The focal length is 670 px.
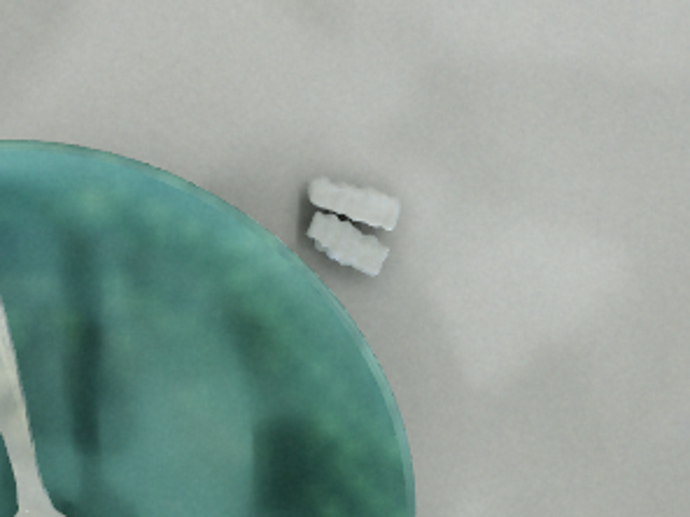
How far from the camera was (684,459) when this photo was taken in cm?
23.0

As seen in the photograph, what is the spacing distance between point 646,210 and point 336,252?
11.1cm

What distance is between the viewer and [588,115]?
0.207 meters

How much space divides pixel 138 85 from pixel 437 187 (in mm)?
93

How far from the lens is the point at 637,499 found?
228 millimetres

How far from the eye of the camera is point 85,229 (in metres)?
0.169

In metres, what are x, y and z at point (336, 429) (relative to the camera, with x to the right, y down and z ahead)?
(-0.001, 0.044, 0.169)

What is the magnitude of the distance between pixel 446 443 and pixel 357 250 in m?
0.071

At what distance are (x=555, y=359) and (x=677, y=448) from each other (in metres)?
0.070

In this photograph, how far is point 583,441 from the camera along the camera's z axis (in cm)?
22.0

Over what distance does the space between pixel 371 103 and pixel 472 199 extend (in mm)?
42

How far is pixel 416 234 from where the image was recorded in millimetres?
200

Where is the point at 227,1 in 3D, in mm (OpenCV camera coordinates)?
(-32, -75, 183)

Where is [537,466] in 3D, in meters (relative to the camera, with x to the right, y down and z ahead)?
(0.068, 0.070, 0.217)

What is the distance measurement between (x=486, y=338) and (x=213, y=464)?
3.66 inches

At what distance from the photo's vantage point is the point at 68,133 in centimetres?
17.9

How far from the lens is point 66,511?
0.188 metres

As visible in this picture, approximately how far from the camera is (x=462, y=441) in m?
0.211
